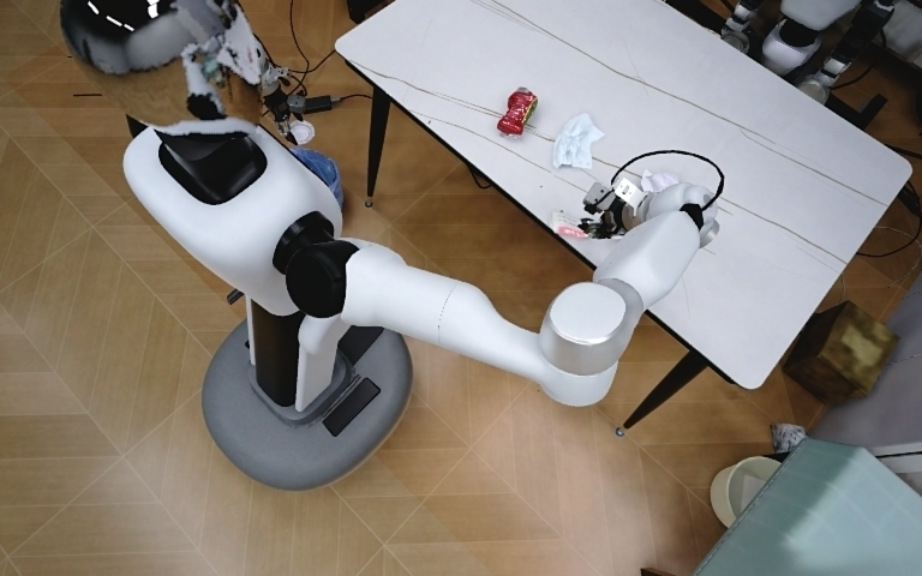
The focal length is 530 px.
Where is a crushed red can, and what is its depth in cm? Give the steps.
Position in the image: (508, 125)
Edge pixels: (508, 136), (528, 90)
Apparent size = sqrt((528 - 508)^2 + (136 - 90)^2) = 50 px
Real size: about 12.2 cm
Distance from the camera = focal length * real size / apparent size = 530 * 12.2 / 50 = 129.3 cm
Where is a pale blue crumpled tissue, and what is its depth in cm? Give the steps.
Position in the image: (580, 155)
Edge pixels: (558, 135), (590, 148)
Apparent size = sqrt((590 - 558)^2 + (148 - 135)^2) = 35 px
Real size: about 8.3 cm
Distance from the camera = focal length * real size / apparent size = 530 * 8.3 / 35 = 125.7 cm
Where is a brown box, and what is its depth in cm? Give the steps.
Position in the image: (828, 340)
Edge pixels: (811, 394), (868, 314)
Apparent size = sqrt((868 - 811)^2 + (394 - 314)^2) = 98 px
Real size: about 32.1 cm
Distance from the camera = focal length * real size / apparent size = 530 * 32.1 / 98 = 173.6 cm
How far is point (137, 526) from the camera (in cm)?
160.6
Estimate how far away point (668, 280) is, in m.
0.67
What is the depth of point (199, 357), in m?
1.81
